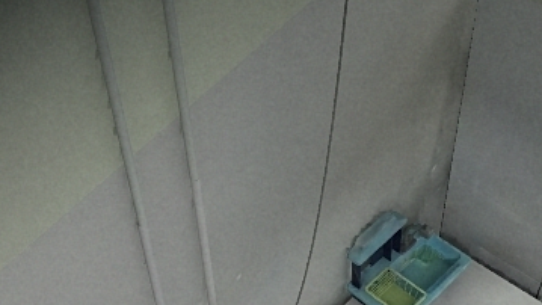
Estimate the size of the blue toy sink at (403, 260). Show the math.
Physical size ≈ 35.3 cm
Endpoints: (361, 303), (433, 231)
Apparent size = √((433 − 361)² + (303 − 231)²) = 102 px
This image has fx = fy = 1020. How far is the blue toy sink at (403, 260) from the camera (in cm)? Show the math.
Distance = focal length × physical size / apparent size = 1020 × 35.3 / 102 = 353.0 cm
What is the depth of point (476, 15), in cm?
321.7
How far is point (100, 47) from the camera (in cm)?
191.8
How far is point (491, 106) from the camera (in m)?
3.396
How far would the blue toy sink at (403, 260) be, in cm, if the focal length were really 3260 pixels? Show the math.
Distance = focal length × physical size / apparent size = 3260 × 35.3 / 102 = 1128.2 cm
